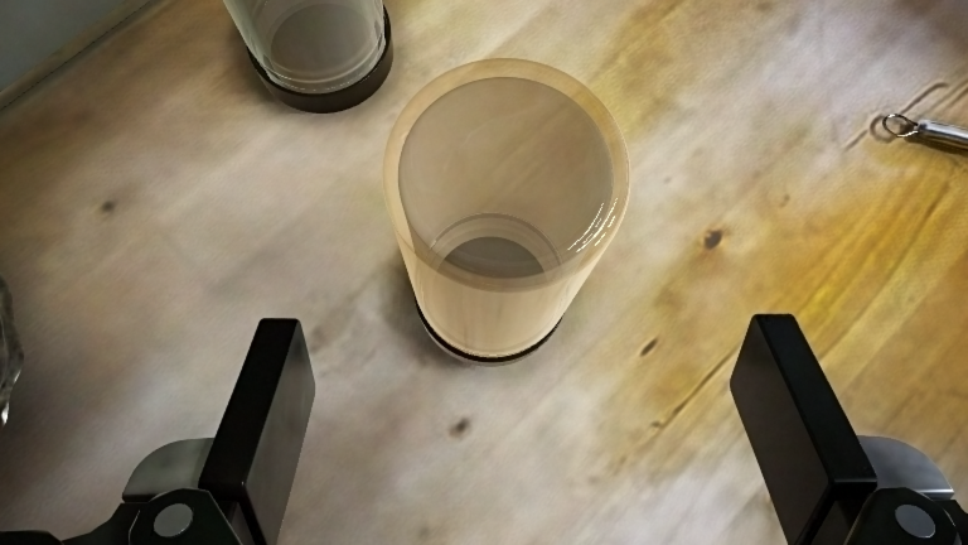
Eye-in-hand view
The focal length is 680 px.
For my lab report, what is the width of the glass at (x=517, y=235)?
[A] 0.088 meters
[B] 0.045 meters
B
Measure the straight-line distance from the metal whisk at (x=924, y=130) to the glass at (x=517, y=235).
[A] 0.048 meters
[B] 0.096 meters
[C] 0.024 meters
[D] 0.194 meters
D
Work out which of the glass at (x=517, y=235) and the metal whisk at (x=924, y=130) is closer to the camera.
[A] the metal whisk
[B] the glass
B
